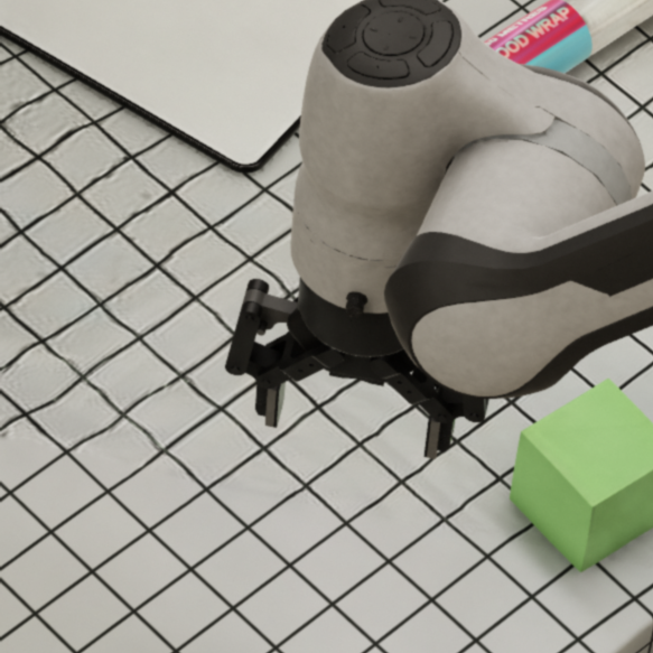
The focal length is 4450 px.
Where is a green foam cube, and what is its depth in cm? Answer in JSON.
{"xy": [581, 449], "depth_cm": 270.7}
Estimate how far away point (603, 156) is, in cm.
228.2
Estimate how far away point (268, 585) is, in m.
2.71
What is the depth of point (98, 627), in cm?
267.9
